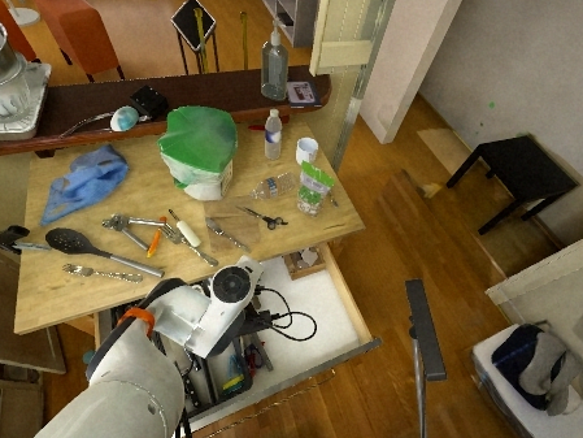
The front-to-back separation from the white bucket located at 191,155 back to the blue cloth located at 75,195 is six inches.
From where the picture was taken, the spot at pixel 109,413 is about eleven inches away.
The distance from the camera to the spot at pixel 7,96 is thirty-five inches.
